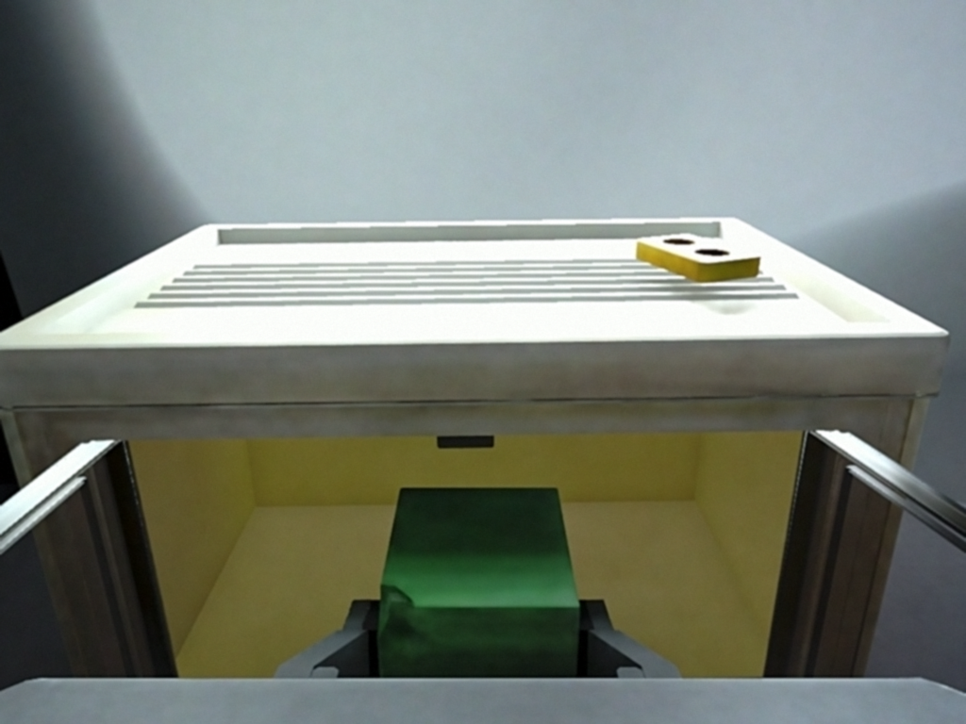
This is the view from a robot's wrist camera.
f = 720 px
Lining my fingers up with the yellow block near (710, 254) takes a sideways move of 3 in right.
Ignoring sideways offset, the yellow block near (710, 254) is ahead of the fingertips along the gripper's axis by 3 in.
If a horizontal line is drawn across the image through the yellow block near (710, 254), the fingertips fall below it.
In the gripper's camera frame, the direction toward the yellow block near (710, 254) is up.
